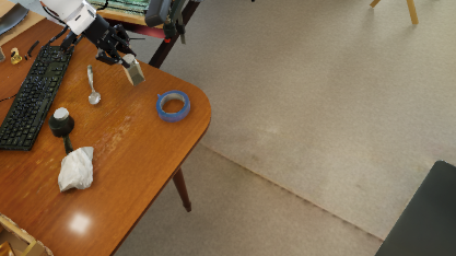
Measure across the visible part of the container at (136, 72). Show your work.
Actual size ≈ 10.9 cm
Opposite edges: (126, 54), (139, 84)
Apparent size = sqrt((139 - 126)^2 + (84 - 54)^2) = 33 px
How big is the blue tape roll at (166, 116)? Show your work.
Actual size ≈ 10.5 cm
Opposite edges: (156, 110), (189, 102)
Apparent size = sqrt((189 - 156)^2 + (110 - 102)^2) = 34 px
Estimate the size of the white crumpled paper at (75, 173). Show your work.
Actual size ≈ 10.9 cm
Opposite edges: (75, 149), (75, 188)
Apparent size = 188 - 149 = 39 px
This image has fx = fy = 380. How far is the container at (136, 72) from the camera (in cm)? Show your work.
Distance = focal length * actual size / apparent size = 380 * 10.9 / 33 = 125.5 cm
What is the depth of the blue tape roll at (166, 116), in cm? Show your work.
Distance = focal length * actual size / apparent size = 380 * 10.5 / 34 = 117.4 cm
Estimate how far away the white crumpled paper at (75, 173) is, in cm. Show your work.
Distance = focal length * actual size / apparent size = 380 * 10.9 / 39 = 106.2 cm
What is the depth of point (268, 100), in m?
2.144
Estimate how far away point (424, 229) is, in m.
1.598
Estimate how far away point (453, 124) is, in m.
1.906
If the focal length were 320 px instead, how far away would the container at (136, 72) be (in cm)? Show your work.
Distance = focal length * actual size / apparent size = 320 * 10.9 / 33 = 105.7 cm
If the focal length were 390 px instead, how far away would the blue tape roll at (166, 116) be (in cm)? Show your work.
Distance = focal length * actual size / apparent size = 390 * 10.5 / 34 = 120.4 cm
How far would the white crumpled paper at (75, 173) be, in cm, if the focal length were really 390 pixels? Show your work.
Distance = focal length * actual size / apparent size = 390 * 10.9 / 39 = 109.0 cm
